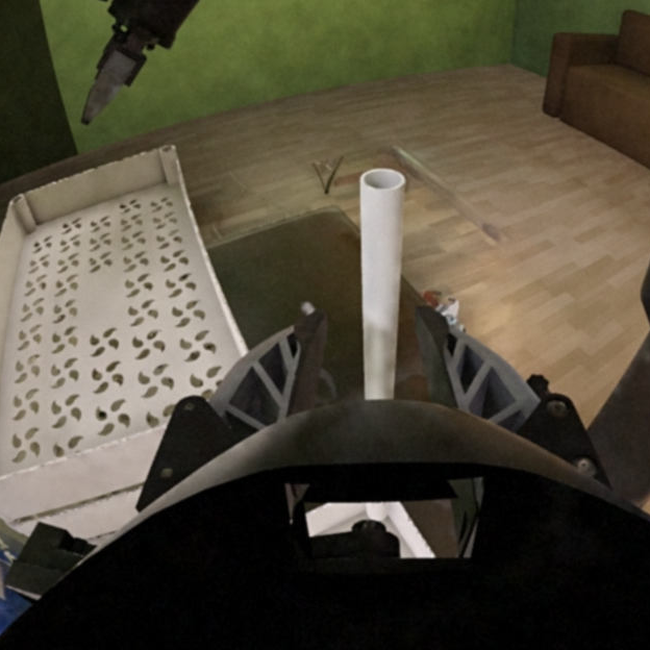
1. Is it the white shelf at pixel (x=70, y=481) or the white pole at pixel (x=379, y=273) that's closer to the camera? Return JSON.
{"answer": "white pole"}
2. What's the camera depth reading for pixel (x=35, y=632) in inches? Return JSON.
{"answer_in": 0.5}
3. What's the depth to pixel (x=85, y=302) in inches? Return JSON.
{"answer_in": 13.8}
